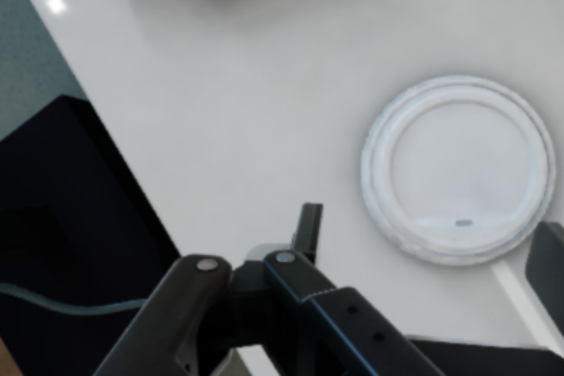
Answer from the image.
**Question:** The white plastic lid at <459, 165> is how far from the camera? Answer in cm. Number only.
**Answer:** 22

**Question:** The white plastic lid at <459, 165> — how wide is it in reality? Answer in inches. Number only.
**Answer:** 4

